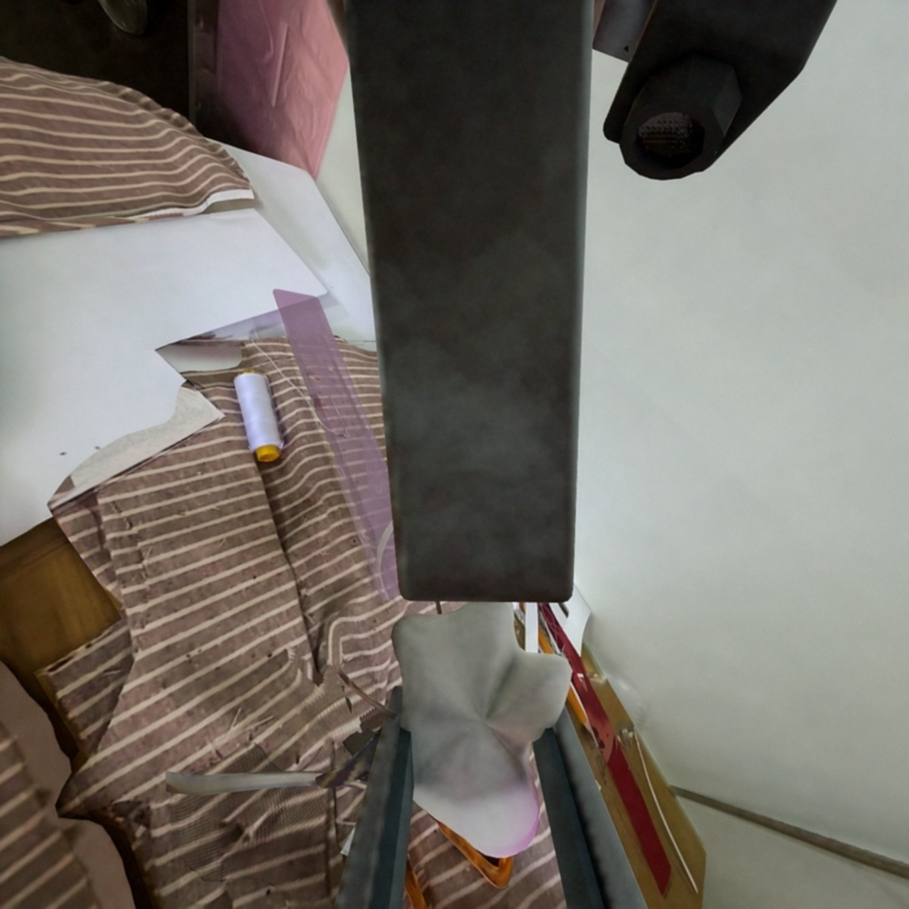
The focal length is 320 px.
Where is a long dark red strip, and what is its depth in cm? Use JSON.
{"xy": [589, 702], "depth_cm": 29.3}
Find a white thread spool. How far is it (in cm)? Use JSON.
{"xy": [251, 387], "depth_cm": 20.8}
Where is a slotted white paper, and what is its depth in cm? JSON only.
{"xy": [579, 611], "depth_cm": 30.1}
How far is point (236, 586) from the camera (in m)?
0.17
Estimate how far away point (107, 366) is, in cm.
18.1
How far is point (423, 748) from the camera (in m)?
0.08
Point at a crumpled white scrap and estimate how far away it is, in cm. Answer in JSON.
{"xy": [470, 731], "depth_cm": 8.2}
